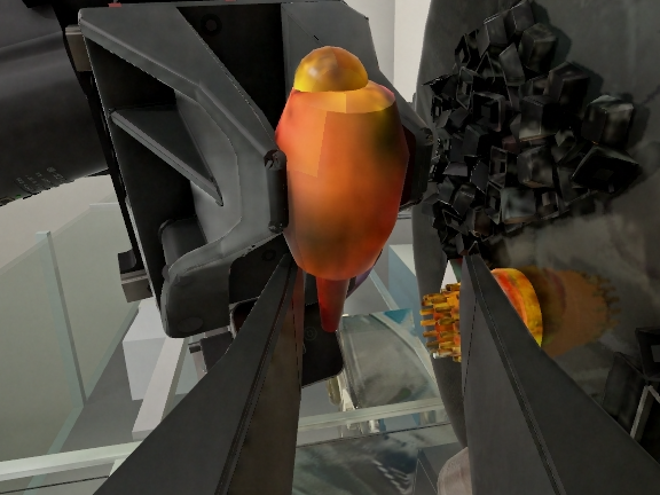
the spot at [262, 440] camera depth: 6.8 cm
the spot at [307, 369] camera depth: 20.5 cm
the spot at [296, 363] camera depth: 8.9 cm
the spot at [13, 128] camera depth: 19.5 cm
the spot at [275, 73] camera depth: 14.0 cm
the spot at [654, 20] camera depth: 15.5 cm
